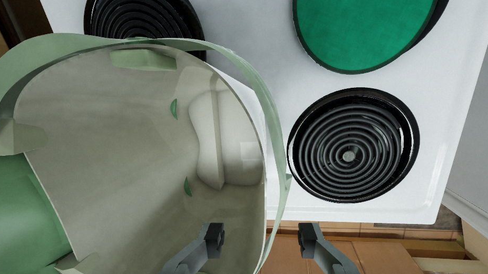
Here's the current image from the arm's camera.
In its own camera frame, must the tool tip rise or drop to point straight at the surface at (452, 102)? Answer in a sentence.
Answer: Nudge it up.
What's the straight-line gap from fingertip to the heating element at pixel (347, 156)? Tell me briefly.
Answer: Something like 9.9 in.
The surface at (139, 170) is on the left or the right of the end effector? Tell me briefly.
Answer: From what I can see, left.
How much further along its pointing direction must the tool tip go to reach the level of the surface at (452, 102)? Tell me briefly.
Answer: Still 6.9 in.
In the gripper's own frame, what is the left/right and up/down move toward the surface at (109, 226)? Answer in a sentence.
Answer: It's 6.8 in left and 1.6 in down.
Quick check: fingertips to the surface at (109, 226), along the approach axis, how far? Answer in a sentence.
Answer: That'd be 1.6 in.
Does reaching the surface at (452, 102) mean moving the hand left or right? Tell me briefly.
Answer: Easy: right.
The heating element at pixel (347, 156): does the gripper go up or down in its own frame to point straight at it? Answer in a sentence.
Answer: The gripper should go down.
